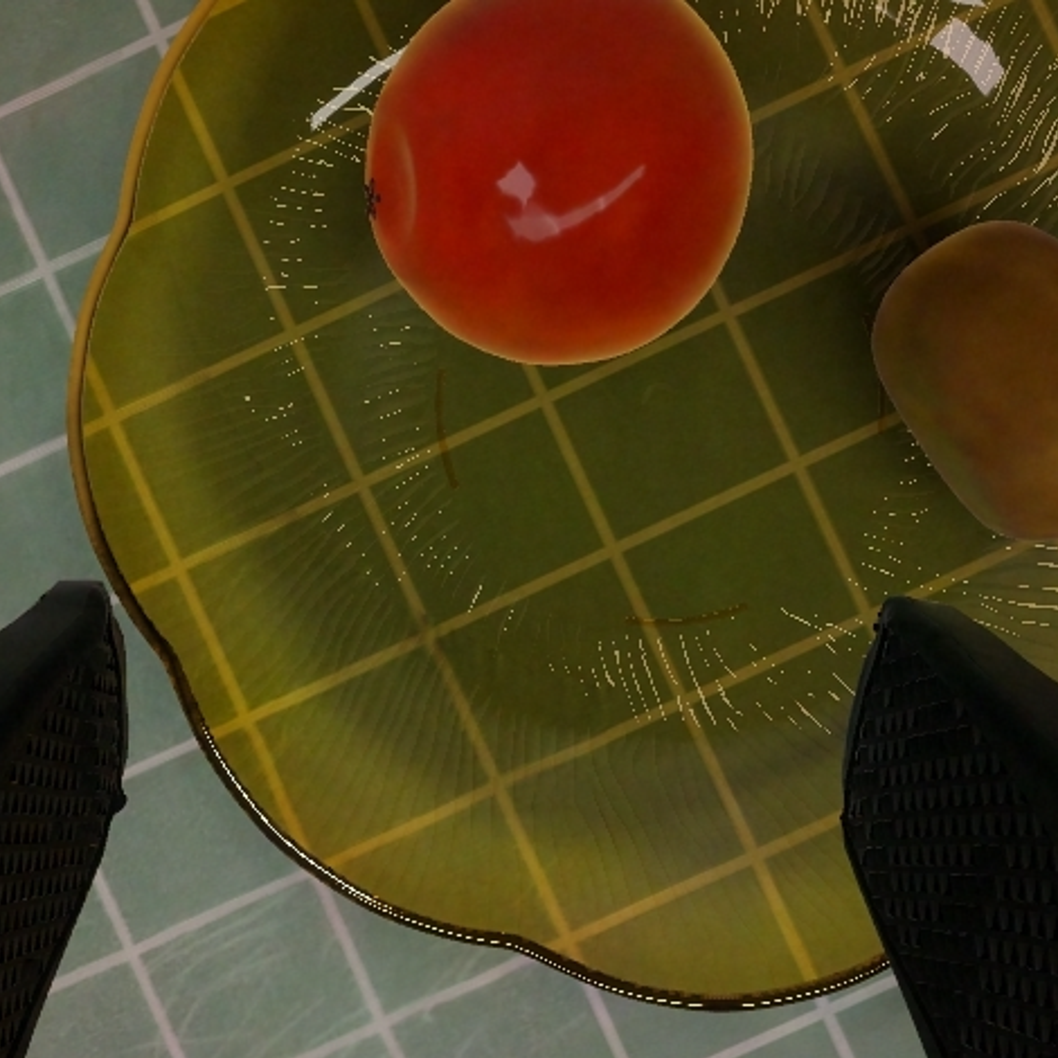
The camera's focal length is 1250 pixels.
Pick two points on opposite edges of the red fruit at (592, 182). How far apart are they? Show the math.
Actual size: about 7.4 cm
Endpoints: (364, 182), (751, 182)
Size in the image = 751 - 364 = 387 px
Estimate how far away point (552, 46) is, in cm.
21.2
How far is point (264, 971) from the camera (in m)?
0.290
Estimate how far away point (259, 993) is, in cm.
29.0
